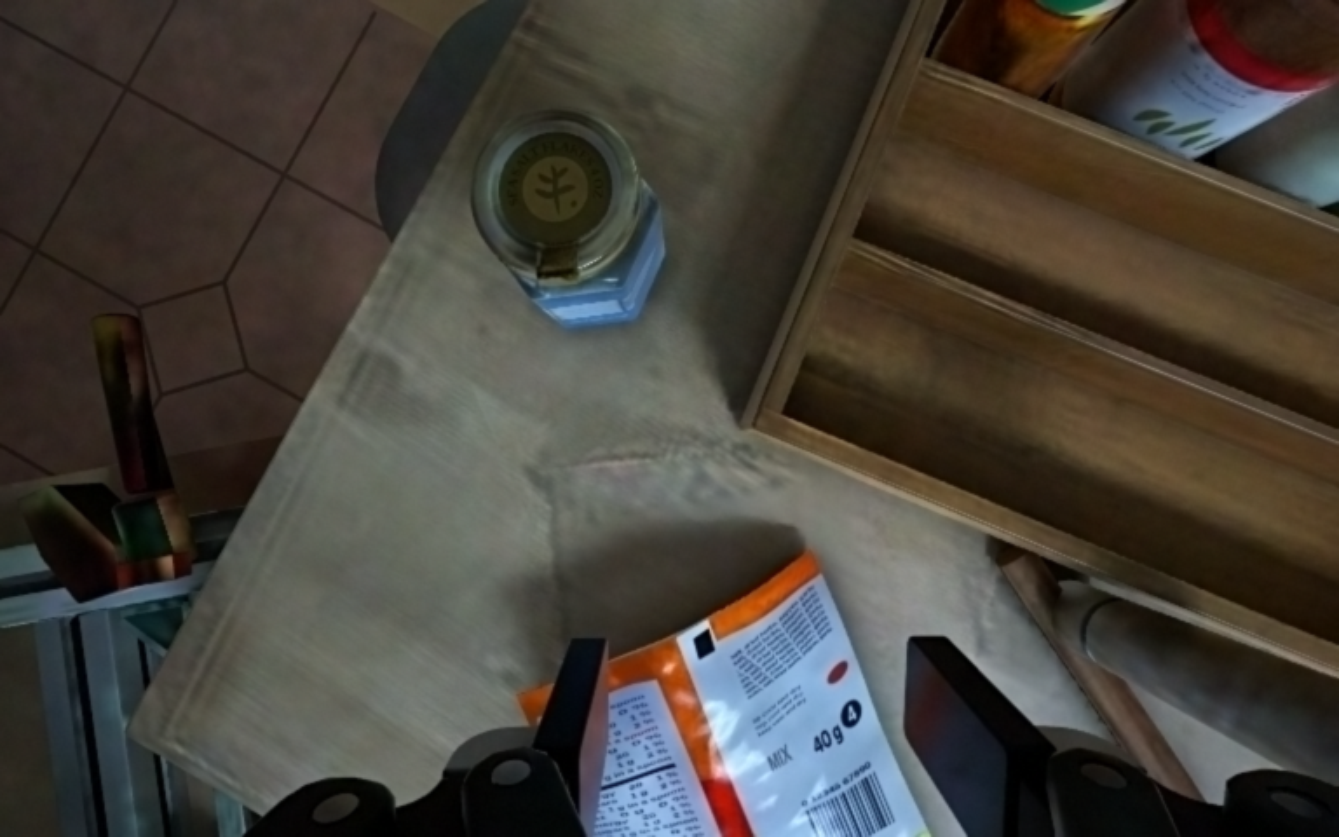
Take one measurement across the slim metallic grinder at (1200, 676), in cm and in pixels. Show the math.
Physical size ≈ 2.5 cm
Endpoints: (1187, 714), (1217, 633)
Size in the image = √((1217 − 1187)² + (714 − 633)²) = 86 px
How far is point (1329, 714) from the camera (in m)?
0.137
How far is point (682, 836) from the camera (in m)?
0.222
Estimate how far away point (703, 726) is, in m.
0.216
